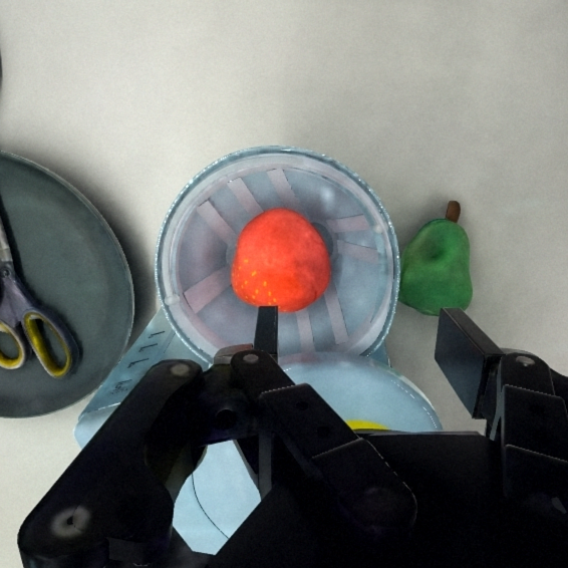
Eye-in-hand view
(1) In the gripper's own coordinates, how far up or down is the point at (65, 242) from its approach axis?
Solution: 30 mm down.
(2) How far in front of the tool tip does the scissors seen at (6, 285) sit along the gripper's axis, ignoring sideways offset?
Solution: 224 mm.
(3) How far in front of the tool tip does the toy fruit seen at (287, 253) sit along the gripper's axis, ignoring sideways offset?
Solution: 44 mm.
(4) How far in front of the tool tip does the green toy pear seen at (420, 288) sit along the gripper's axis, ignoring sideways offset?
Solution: 172 mm.
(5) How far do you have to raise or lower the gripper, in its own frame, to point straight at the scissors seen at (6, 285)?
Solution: 67 mm down.
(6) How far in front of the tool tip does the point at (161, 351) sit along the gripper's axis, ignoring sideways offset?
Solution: 94 mm.
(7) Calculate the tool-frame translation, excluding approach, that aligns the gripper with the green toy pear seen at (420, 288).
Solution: 82 mm right, 49 mm down.
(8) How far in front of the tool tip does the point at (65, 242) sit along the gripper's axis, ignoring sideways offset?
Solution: 237 mm.
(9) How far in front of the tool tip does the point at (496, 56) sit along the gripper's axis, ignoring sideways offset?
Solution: 240 mm.
